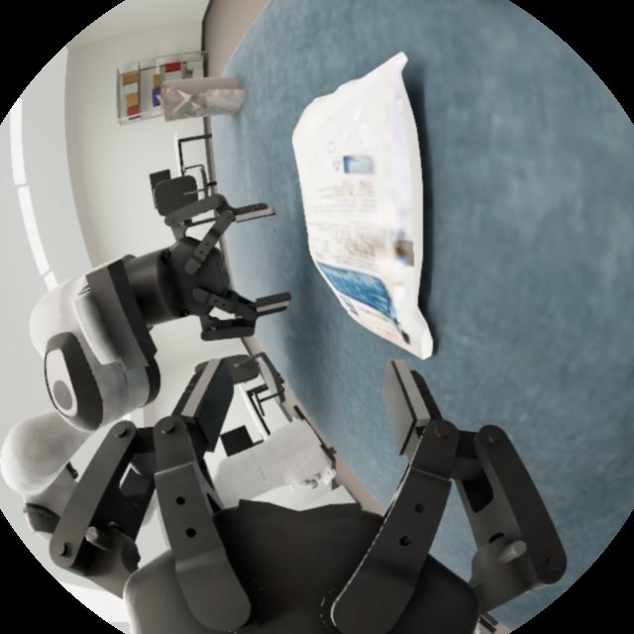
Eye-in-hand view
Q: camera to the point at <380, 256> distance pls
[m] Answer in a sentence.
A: Seen from the camera, the point at <380, 256> lies at a depth of 0.137 meters.
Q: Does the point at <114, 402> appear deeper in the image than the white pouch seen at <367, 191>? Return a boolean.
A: True
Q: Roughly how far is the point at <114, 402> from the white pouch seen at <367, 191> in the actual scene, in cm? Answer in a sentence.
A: In the real scene, the point at <114, 402> and the white pouch seen at <367, 191> are separated by 30.1 centimeters, point to point.
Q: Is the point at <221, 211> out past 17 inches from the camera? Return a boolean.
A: False
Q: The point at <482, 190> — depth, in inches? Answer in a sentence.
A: The camera is separated from the point at <482, 190> by 3.8 inches.
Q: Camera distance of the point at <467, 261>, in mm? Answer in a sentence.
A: The point at <467, 261> has a depth from the camera of 122 millimeters.
